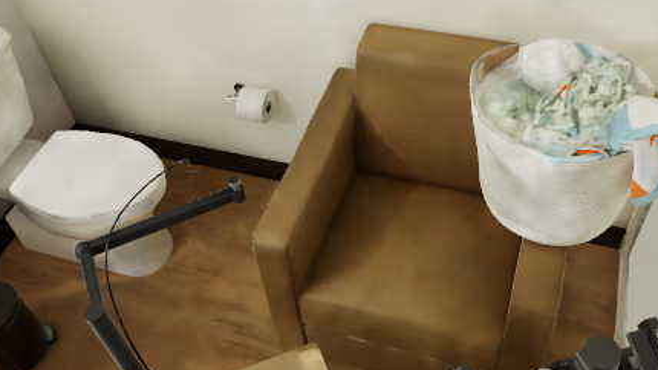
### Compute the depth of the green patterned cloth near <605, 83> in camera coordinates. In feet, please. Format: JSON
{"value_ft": 5.0}

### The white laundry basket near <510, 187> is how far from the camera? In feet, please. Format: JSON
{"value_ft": 5.2}

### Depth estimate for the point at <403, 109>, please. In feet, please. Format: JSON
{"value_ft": 6.6}

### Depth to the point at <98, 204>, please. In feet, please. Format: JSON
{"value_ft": 7.3}

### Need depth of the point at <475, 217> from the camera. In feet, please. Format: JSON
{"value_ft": 6.7}

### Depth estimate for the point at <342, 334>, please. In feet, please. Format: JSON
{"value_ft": 6.6}

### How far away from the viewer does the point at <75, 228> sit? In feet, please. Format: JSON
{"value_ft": 7.5}

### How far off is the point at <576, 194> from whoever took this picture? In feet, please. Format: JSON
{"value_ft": 4.9}

